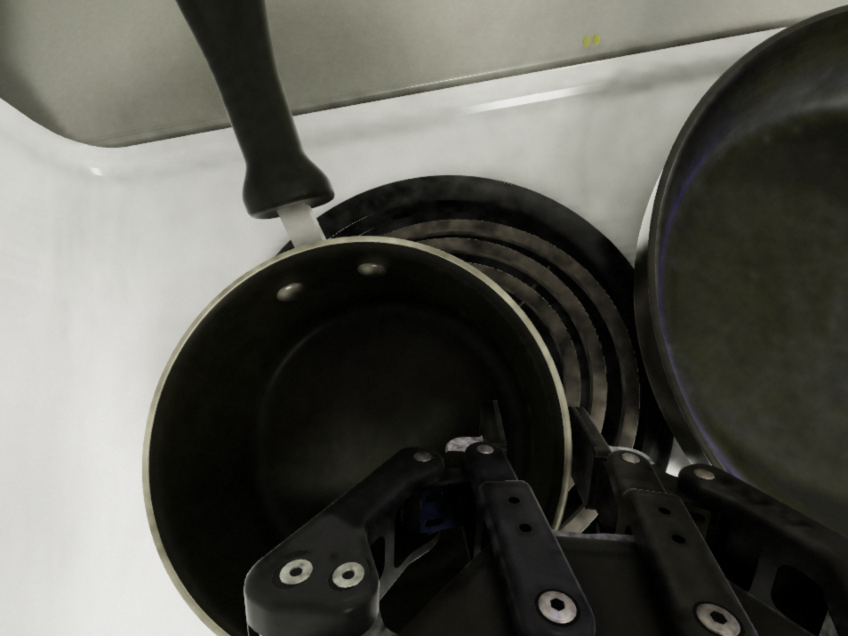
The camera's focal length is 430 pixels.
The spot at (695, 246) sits 12.3 centimeters from the gripper's fingertips.
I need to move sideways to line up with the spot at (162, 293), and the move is 19.3 centimeters left.
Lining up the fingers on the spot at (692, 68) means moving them 10.3 centimeters right and 16.4 centimeters up.
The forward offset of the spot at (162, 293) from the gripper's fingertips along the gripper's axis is 7.0 centimeters.
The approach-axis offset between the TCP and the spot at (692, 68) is 12.2 centimeters.
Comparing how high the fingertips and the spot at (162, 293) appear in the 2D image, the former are lower.
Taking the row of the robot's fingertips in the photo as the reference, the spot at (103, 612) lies below it.
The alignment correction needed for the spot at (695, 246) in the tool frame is 8.5 centimeters right and 6.8 centimeters up.
